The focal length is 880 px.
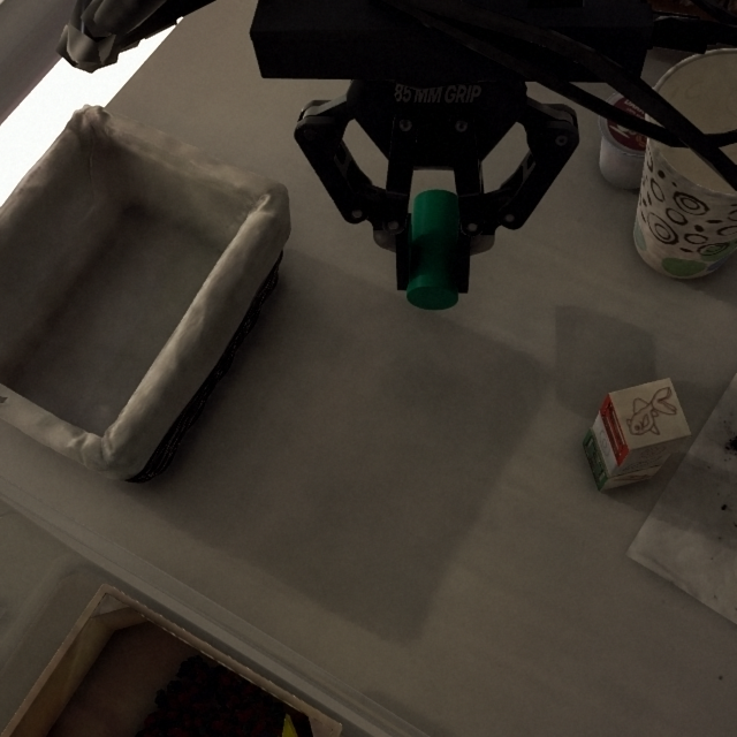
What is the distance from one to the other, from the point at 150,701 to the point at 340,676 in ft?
0.32

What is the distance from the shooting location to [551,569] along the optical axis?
1.568 feet

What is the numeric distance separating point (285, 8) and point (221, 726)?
33.9 cm

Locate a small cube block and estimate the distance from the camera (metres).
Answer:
[632,477], 0.474 metres

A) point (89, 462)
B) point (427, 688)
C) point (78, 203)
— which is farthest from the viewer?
point (78, 203)

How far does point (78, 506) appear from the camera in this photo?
51.8cm

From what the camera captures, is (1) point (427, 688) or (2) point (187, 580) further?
(2) point (187, 580)

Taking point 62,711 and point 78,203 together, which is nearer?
point 62,711

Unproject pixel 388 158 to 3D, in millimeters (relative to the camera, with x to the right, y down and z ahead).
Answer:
(10, -103, 431)

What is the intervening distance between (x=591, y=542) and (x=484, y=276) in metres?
0.17

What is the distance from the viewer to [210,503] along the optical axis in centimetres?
51.0

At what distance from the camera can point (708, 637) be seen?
458 mm

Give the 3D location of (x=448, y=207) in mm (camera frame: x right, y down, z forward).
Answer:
(44, -88, 483)

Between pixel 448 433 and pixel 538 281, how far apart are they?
0.11 metres

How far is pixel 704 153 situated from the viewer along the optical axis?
0.881ft

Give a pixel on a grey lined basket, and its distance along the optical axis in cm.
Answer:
[105,282], 55.9 cm

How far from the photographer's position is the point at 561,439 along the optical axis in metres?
0.50

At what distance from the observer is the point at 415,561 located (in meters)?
0.49

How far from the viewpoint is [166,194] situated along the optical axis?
0.55 metres
